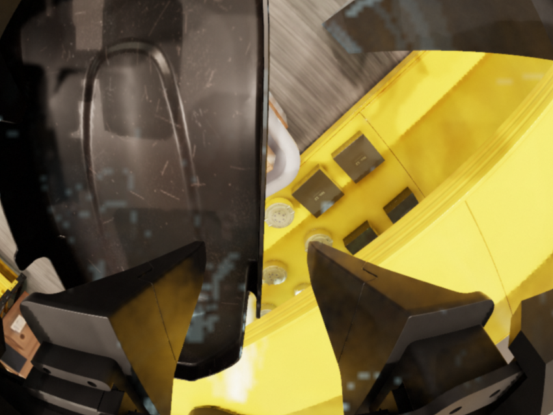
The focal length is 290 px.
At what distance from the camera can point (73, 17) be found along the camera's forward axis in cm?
8.9

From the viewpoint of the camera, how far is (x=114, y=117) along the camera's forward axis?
121 mm

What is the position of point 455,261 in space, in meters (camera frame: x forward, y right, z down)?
(0.368, 0.267, 0.081)

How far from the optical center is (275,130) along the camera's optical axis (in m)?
0.49

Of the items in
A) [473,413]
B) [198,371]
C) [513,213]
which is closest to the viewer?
[473,413]

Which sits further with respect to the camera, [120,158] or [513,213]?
[513,213]

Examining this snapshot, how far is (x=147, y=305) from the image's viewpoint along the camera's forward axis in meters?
0.06

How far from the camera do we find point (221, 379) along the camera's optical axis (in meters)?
0.52

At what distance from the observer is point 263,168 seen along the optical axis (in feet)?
0.30

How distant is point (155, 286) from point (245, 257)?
9.0 centimetres

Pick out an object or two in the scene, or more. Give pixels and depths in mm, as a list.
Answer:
- black square box [312, 191]: 851 mm
- round disc [278, 269]: 1000 mm

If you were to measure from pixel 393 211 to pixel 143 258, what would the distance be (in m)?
0.85

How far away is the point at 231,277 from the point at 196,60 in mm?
122

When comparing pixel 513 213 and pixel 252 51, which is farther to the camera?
pixel 513 213

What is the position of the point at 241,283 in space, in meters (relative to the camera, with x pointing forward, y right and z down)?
(0.172, -0.021, 0.047)

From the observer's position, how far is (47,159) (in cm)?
12.5

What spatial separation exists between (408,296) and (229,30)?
0.11 m

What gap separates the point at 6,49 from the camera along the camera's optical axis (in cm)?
7.9
